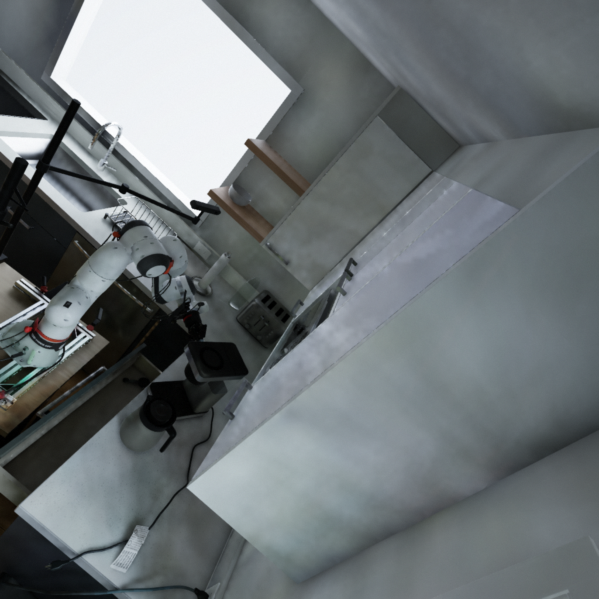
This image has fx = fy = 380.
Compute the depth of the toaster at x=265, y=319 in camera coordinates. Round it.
About 2.4m.
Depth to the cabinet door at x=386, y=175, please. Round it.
Looks like 2.0m.
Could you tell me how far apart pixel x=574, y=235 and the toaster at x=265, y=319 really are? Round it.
My estimate is 2.0m.
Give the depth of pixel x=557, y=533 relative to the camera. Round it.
Looks like 0.6m.
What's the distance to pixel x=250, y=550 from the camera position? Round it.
1.3m, roughly.
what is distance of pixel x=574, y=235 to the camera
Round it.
0.6m, roughly.
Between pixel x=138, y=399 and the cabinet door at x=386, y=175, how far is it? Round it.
Roughly 1.6m.
